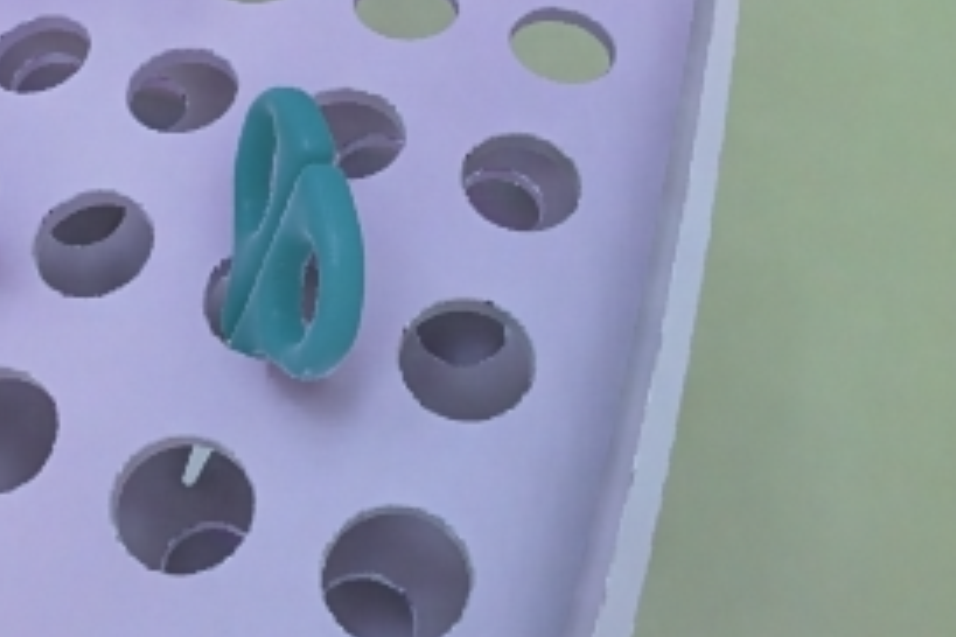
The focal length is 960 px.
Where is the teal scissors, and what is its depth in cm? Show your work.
Pixel: (264, 288)
Endpoints: (287, 370), (311, 95)
Size in pixels = √((311 - 287)² + (370 - 95)²) = 276 px
Physical size ≈ 4.7 cm
Distance = focal length · physical size / size in pixels = 960 · 4.7 / 276 = 16.3 cm
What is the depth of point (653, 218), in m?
0.199
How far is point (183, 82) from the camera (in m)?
0.309
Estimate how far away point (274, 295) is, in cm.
17.1
